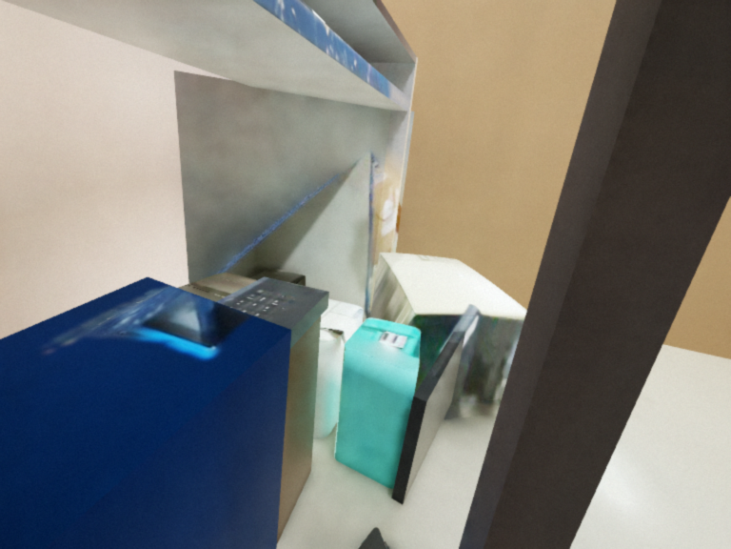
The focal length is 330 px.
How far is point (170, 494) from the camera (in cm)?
20.1
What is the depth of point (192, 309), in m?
0.288
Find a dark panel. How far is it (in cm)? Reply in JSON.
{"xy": [432, 396], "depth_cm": 49.3}
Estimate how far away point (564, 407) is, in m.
0.158
